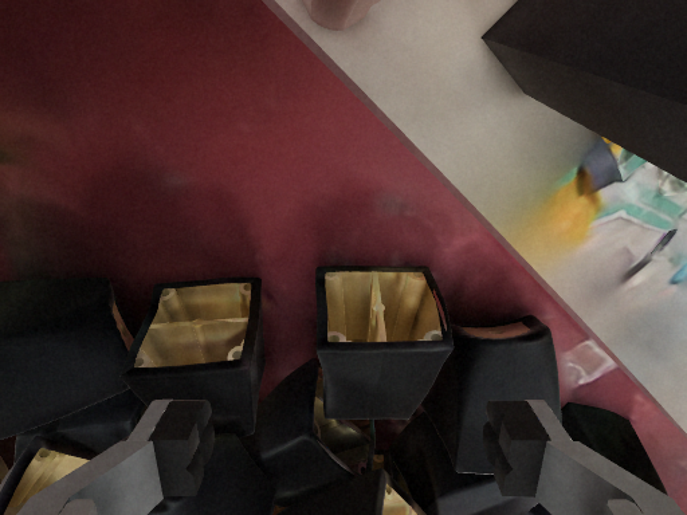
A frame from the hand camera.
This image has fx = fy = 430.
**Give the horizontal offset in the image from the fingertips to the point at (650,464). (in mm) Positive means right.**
+185

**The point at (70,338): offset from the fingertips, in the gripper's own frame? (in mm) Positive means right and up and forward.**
(-121, -14, +66)

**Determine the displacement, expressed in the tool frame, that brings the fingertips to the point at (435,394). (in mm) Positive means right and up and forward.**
(+53, -81, +114)

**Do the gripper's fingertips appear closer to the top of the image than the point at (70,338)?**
no

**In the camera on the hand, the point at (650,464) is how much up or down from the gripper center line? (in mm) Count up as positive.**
-124

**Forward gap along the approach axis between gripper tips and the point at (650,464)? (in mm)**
104

